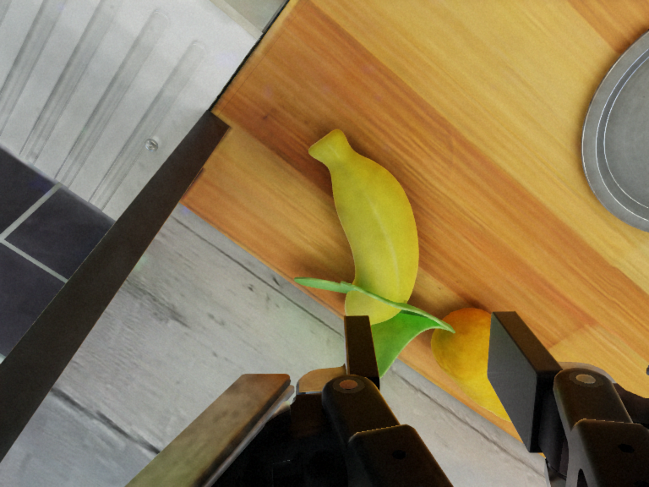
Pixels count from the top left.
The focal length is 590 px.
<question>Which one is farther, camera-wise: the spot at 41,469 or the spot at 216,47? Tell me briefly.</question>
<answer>The spot at 216,47.</answer>
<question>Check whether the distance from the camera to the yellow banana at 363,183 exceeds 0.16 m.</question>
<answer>yes</answer>
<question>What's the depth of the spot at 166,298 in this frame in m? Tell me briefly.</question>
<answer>Roughly 0.234 m.</answer>
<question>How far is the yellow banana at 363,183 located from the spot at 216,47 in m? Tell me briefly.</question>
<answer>Approximately 0.080 m.</answer>
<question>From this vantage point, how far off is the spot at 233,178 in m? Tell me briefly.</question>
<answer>About 0.266 m.</answer>
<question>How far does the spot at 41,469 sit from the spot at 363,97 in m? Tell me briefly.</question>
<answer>About 0.172 m apart.</answer>
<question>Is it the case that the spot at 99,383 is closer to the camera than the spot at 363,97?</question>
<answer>yes</answer>
